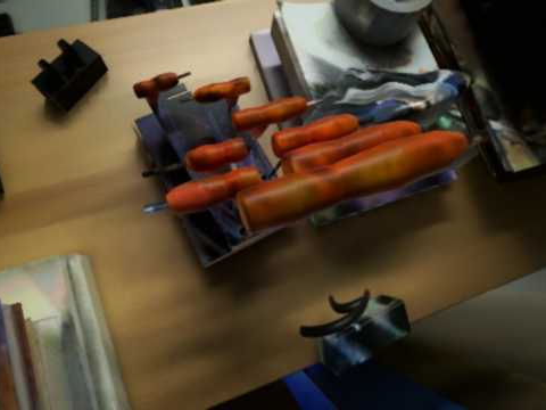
Estimate how far from the lens pixel (193,146) is. Use centimetres. Answer: Its depth is about 31.4 cm.
Calculate the distance from the hex key near (248,121) to pixel (193,146). Use centimetres. Answer: approx 8.9 cm
What distance is the hex key near (248,121) from the camera at? Use centimetres. Answer: The camera is 25.1 cm from the hex key near (248,121).
Compute the norm of the vector from pixel (303,344) to pixel (80,83). Use centimetres. Answer: 41.2 cm or so.
Camera distance of pixel (397,234)? Use centimetres. Answer: It's roughly 42.4 cm from the lens.
Any idea how far pixel (76,89) is from pixel (397,234)? Use centimetres. Answer: Around 44.4 cm.
